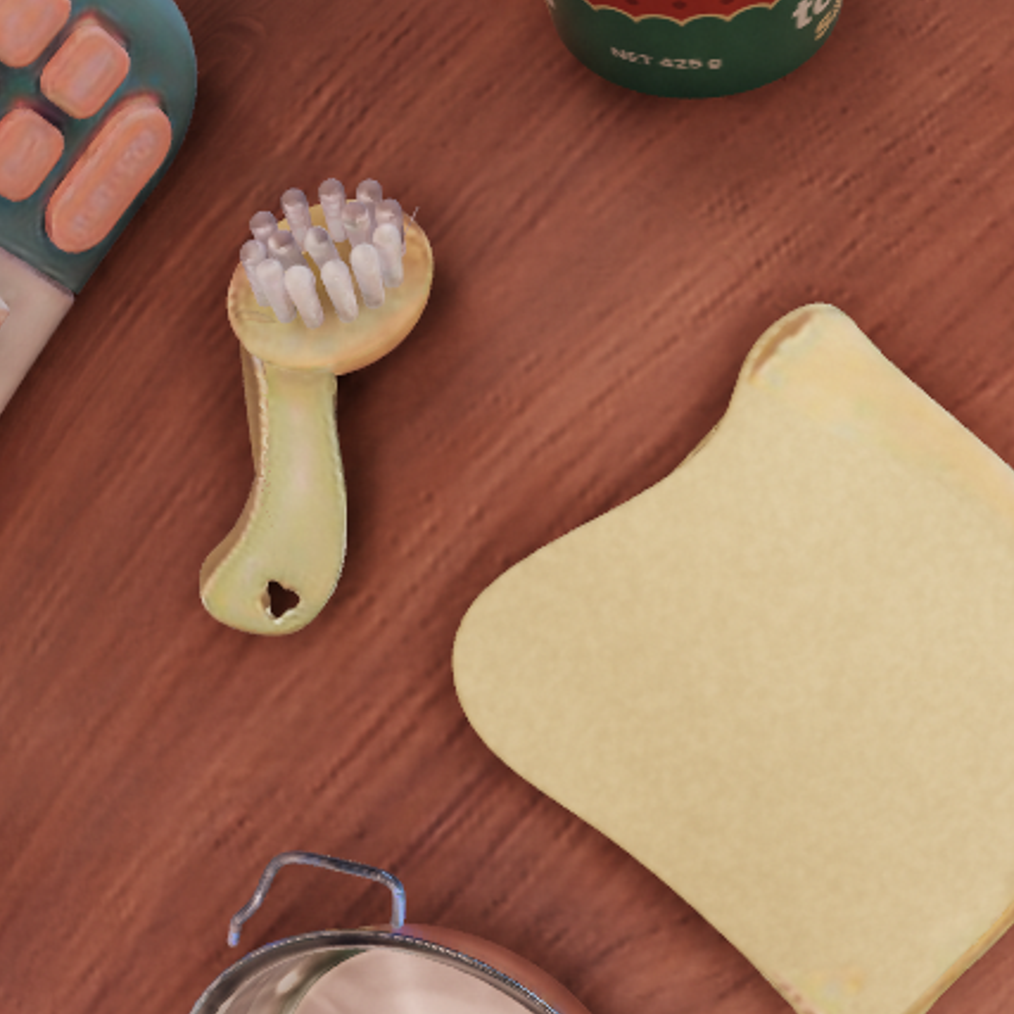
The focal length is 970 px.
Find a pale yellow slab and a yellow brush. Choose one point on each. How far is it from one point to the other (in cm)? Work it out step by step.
Pale yellow slab: pixel (834, 796), depth ~ 16.7 cm
Yellow brush: pixel (338, 309), depth ~ 15.9 cm
Difference across the image ~ 12.3 cm
Depth difference = 16.7 - 15.9 = 0.8 cm
Total distance = sqrt(difference across the image**2 + depth difference**2) = sqrt(12.3**2 + 0.8**2) = 12.3 cm
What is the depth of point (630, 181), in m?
0.18
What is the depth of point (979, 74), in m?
0.17
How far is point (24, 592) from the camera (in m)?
0.20
